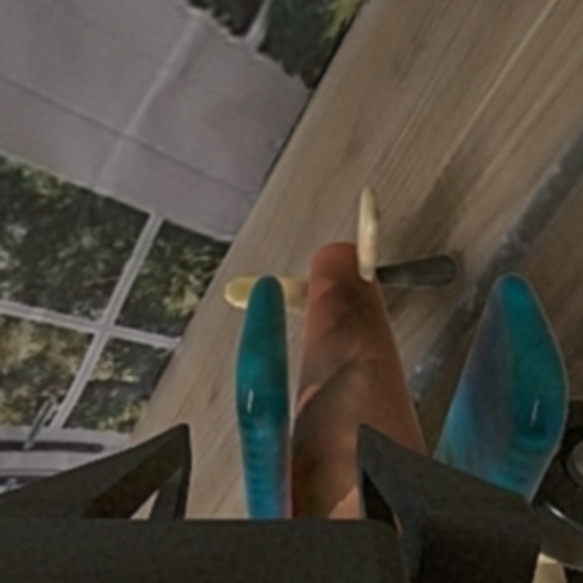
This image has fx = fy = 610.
### Let me know whether the spot at <249, 15> is farther from the camera than 20 cm.
Yes

### What's the as-the-crow-flies distance from the spot at <249, 15> to the spot at <444, 138>, in centimeters? Just the number.
17.5

### What distance separates the spot at <134, 5> from the camera, in centimeters? Just the number.
44.9

### What's the depth to the spot at <372, 293>, in centimeters? Just the number.
34.8

### Estimate the distance between the camera and the spot at <444, 138>. Give it in centimeters. Just the number.
43.7

